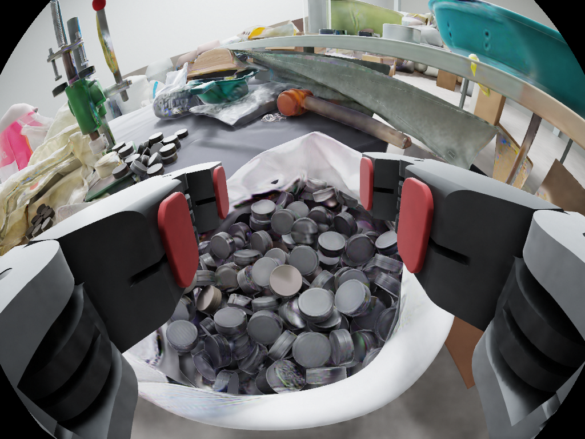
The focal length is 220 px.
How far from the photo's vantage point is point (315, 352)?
16.9 centimetres

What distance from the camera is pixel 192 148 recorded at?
1.346 ft

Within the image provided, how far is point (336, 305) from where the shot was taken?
0.647 ft

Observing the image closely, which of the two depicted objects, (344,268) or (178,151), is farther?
(178,151)

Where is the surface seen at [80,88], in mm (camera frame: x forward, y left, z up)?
(211, 359, 221)

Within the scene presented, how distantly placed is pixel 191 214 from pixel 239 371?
19.3 cm

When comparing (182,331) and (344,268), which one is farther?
(344,268)

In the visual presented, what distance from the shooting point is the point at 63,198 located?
336 mm

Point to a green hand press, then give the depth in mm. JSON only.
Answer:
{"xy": [85, 111], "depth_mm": 238}

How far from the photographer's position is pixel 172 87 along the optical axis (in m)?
0.528

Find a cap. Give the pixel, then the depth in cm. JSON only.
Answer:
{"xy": [309, 357], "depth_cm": 16.6}

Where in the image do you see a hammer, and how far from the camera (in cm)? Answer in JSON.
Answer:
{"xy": [308, 103], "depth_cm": 45.0}

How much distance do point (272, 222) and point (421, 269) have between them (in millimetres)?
233

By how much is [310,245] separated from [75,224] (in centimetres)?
29.4

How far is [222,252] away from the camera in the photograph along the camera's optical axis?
0.889 feet

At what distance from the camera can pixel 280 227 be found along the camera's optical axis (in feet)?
0.948

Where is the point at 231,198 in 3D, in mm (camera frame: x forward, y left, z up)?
(281, 78, 28)

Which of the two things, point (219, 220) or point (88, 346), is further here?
point (219, 220)

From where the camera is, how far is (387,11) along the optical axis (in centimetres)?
39.3

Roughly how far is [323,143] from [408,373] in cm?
27.7
